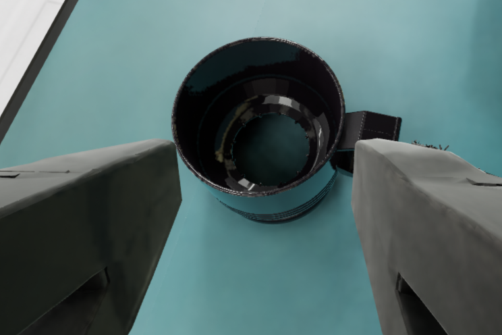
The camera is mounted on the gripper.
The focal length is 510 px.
<question>Please estimate how far the black container at column 312, row 92 lies ahead of the gripper tips along its pointing axis. [centimeters]</question>
<answer>I'd say 16.3 cm.</answer>
<question>What's the distance to pixel column 332, row 126 from the camera position in centimeters?</question>
<answer>Maybe 24.5 cm.</answer>
<question>Suppose you drive the end effector forward by 50 cm. Would you still come up short of pixel column 450, row 38? (Y/N)</question>
<answer>N</answer>
<question>Which way to the black container at column 312, row 92 from the tool tip, left or right?</question>
<answer>Right for the black container at column 312, row 92.</answer>
<question>Is the gripper lined up with pixel column 332, row 126 to within 4.1 cm? (Y/N)</question>
<answer>N</answer>
<question>What's the lateral misalignment of pixel column 450, row 38 relative to the jaws in centimeters?</question>
<answer>About 9.5 cm to the right.</answer>
